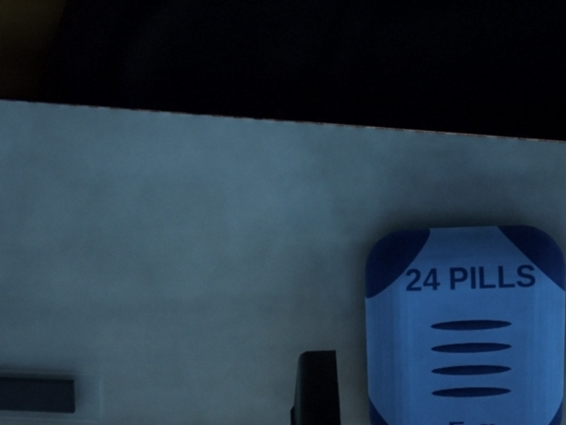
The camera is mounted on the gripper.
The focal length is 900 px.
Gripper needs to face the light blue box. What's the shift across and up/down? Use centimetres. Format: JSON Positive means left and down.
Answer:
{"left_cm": 1, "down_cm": -1}
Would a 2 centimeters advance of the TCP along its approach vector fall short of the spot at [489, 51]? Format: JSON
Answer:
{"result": true}
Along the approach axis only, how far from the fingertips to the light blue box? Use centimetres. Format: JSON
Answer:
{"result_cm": 2}
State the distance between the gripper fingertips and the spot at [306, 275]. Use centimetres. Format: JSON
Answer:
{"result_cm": 6}
